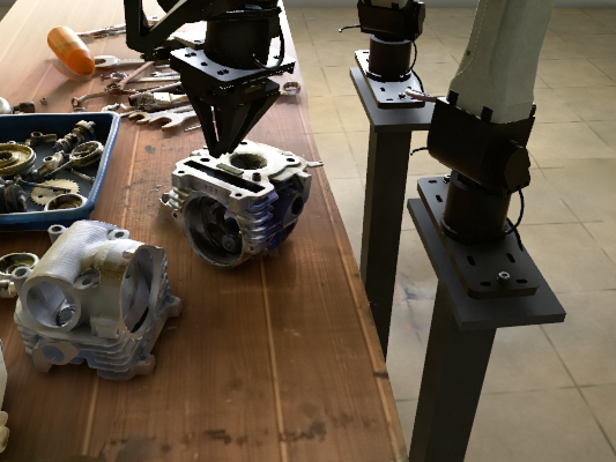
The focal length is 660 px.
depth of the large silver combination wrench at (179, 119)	93.3 cm.
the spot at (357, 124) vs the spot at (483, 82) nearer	The spot at (483, 82).
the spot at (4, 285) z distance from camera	63.0 cm.
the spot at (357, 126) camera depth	235.3 cm.
